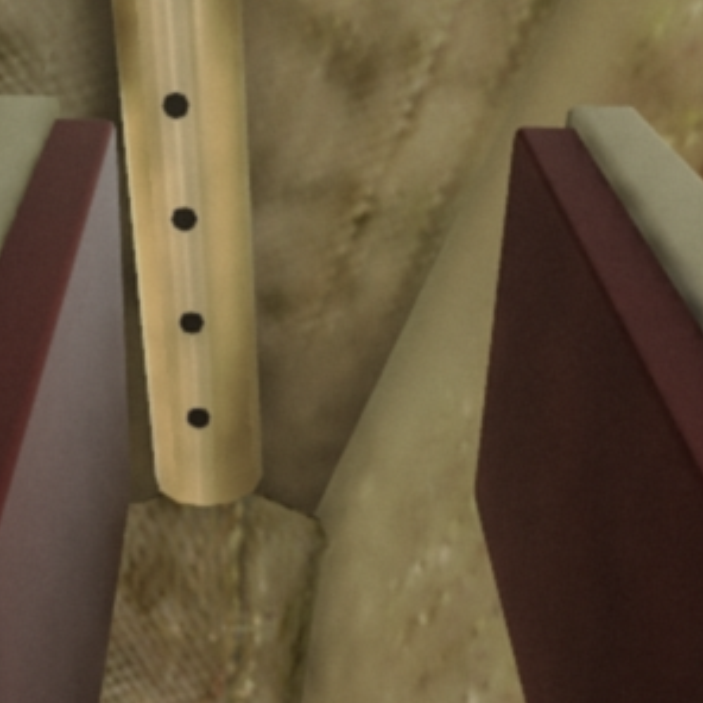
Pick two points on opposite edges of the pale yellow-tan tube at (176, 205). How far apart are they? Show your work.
True size ~ 1.5 cm
Endpoints: (130, 209), (249, 201)
Size in the image = sqrt((249 - 130)**2 + (209 - 201)**2) = 119 px
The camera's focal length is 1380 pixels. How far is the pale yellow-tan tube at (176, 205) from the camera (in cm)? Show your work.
Distance = focal length * true size / size in the image = 1380 * 1.5 / 119 = 17.4 cm
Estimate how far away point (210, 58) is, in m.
0.159
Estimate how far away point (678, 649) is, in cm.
4.4
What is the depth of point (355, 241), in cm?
19.2
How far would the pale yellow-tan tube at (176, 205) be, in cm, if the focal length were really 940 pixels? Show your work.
Distance = focal length * true size / size in the image = 940 * 1.5 / 119 = 11.8 cm
